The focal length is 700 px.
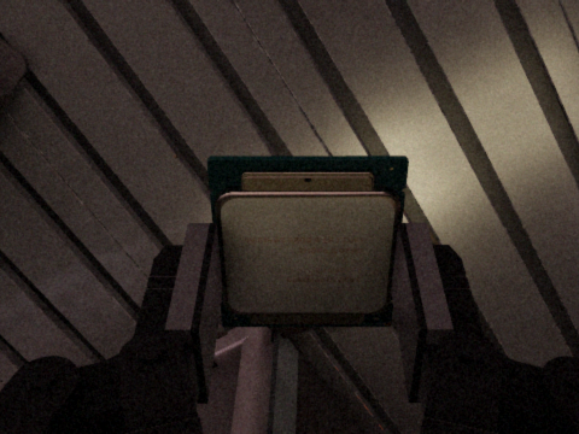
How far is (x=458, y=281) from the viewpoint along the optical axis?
5.98 inches

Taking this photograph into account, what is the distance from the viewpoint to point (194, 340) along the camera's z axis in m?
0.137

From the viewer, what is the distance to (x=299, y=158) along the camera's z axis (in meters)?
0.157

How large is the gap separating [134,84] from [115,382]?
9.02 inches

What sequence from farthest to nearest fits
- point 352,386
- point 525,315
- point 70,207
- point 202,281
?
point 352,386 → point 525,315 → point 70,207 → point 202,281

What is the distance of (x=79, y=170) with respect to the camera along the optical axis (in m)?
0.345

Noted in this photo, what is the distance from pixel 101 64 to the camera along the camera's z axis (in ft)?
1.043

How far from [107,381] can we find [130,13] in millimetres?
215

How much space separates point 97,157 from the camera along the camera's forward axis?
355mm

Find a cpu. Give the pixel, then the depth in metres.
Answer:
(278, 262), 0.170 metres

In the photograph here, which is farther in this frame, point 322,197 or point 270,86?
point 270,86

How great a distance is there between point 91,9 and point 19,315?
18.0cm

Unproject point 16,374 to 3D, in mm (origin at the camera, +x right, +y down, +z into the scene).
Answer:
(-49, 28, 126)

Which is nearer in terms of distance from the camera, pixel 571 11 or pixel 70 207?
pixel 571 11

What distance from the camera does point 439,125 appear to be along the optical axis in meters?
0.328

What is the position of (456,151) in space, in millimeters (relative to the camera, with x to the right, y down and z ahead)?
(80, -31, 334)

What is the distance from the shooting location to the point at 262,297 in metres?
0.177

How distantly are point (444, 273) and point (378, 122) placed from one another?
0.183 meters
